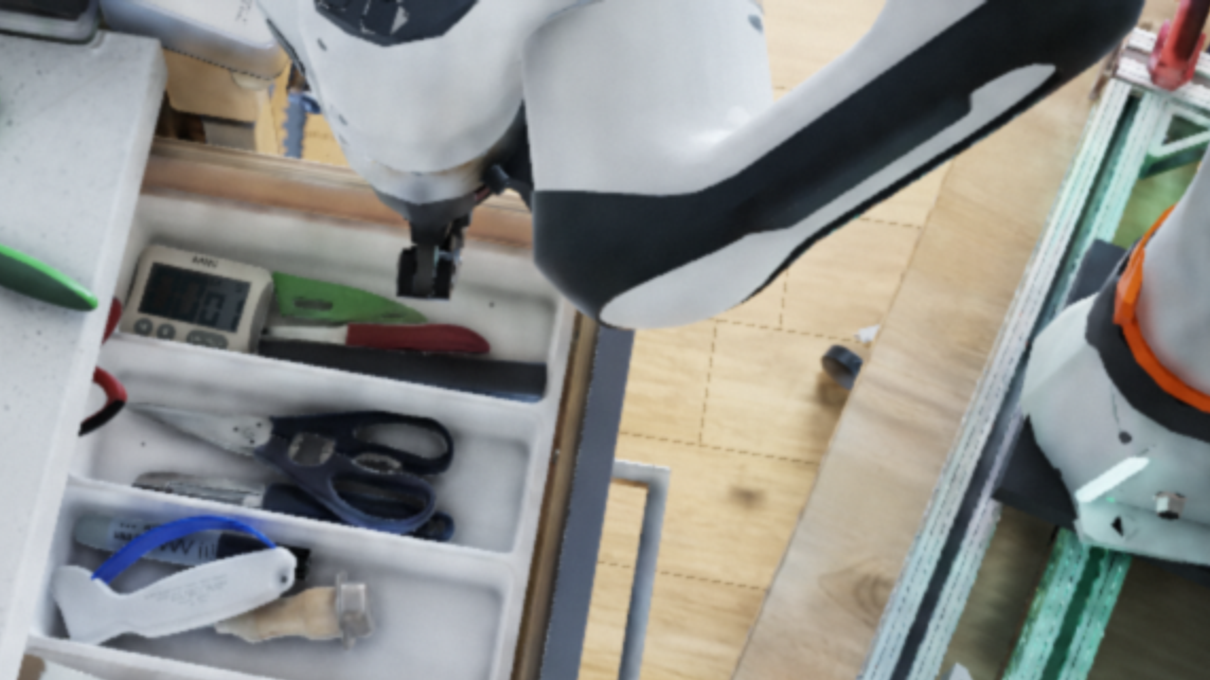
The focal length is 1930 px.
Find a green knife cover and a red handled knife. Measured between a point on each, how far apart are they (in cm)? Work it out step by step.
Green knife cover: pixel (365, 308), depth: about 117.7 cm
Red handled knife: pixel (371, 340), depth: about 116.9 cm
Offset in the image plane: about 2.1 cm
Depth offset = 117.7 - 116.9 = 0.8 cm
Total distance = sqrt(offset in the image plane^2 + depth offset^2) = sqrt(2.1^2 + 0.8^2) = 2.2 cm
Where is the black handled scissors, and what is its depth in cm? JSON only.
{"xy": [287, 428], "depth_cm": 114.8}
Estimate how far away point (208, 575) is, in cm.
109.3
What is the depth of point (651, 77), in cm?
70.8
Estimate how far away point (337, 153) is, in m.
1.552
